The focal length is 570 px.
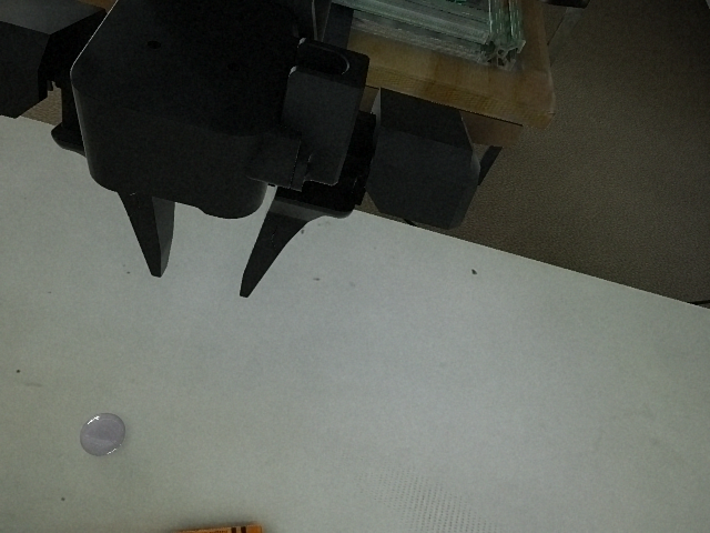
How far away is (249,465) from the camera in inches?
10.63

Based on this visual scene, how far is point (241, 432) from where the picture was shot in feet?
0.912

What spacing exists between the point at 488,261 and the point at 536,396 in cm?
9.5

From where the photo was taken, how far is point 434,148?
0.641ft

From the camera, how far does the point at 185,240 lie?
333 millimetres

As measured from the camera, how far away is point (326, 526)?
0.263 m

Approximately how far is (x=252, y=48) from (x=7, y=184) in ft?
0.812

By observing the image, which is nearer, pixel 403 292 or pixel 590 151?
pixel 403 292

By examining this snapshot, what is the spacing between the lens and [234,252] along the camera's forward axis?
0.336 m

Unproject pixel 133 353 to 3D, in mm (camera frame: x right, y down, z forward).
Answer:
(-112, 44, 288)

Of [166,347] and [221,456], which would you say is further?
[166,347]

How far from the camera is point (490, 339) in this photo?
0.344 m

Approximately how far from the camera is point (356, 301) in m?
0.337

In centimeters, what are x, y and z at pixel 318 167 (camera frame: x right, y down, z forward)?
(-0.9, -2.6, 14.8)

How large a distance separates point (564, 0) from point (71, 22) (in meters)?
0.590

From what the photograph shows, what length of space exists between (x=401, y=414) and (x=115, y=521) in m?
0.143

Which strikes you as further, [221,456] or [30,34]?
[221,456]
